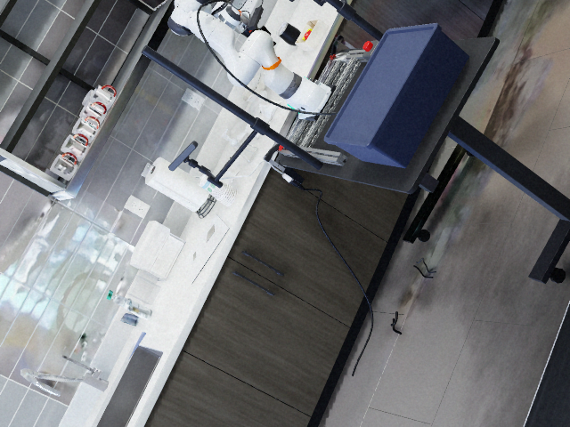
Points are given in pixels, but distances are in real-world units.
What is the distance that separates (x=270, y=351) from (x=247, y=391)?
0.670 feet

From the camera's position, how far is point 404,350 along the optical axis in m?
3.887

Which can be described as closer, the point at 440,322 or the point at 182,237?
the point at 440,322

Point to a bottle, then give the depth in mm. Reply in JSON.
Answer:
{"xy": [136, 310], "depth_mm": 4102}

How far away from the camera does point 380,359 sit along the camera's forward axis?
3998mm

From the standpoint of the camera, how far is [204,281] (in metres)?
3.817

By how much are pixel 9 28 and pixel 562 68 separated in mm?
2528

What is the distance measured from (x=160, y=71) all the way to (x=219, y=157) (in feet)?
1.698

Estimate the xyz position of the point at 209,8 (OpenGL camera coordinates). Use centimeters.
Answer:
(-32.8, 89.6, -386.0)

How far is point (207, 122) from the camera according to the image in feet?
14.781

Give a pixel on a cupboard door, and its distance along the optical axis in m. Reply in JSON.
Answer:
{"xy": [276, 212], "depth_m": 3.997}

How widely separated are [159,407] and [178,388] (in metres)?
0.112

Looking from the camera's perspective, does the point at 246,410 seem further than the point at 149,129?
No

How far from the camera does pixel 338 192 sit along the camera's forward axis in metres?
4.155

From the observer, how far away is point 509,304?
3.473 m

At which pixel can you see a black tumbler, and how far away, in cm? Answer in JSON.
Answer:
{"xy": [288, 36], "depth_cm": 436.2}

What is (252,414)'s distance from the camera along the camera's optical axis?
12.784 feet

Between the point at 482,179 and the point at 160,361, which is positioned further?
the point at 482,179

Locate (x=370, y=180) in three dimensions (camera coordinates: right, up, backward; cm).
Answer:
(30.3, 11.8, -312.2)

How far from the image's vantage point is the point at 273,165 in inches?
152.89
